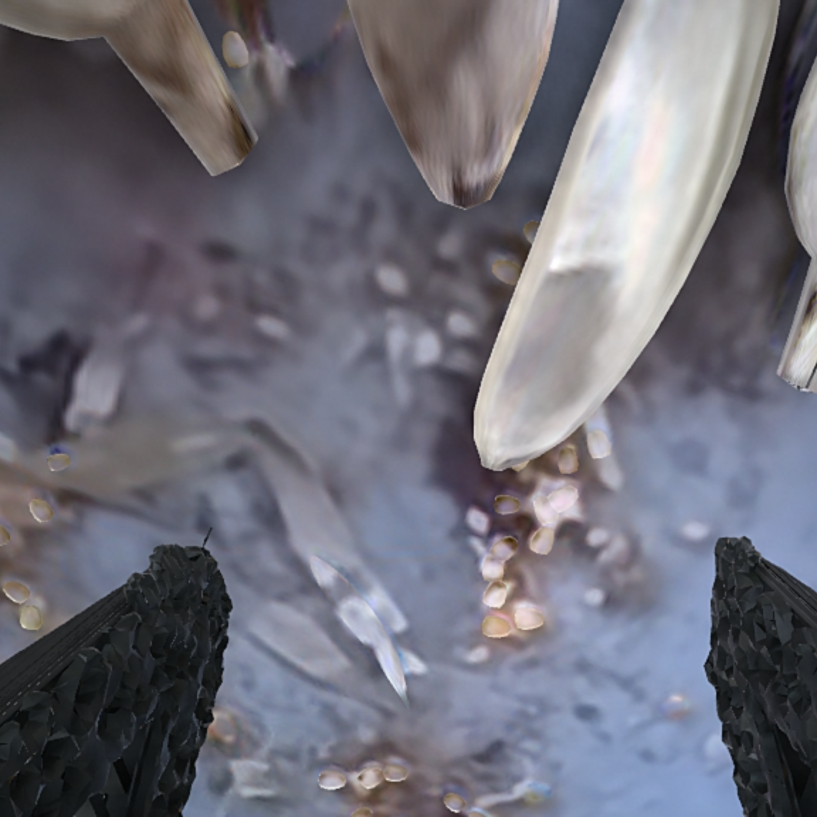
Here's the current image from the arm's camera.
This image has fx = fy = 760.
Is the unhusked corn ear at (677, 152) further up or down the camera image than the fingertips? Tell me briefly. In the camera image, the unhusked corn ear at (677, 152) appears further up.
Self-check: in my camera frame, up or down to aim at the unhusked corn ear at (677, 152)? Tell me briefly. Shift up, then it points at the unhusked corn ear at (677, 152).
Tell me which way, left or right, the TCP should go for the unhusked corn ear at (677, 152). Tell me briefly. Right, judging by the image.
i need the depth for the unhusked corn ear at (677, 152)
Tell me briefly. Somewhere near 178 mm.
